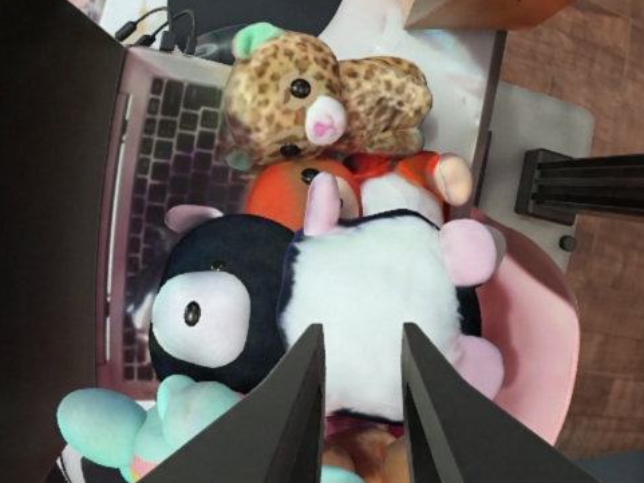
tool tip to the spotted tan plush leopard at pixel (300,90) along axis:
274 millimeters
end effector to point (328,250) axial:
167 millimeters
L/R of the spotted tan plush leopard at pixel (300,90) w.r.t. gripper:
left
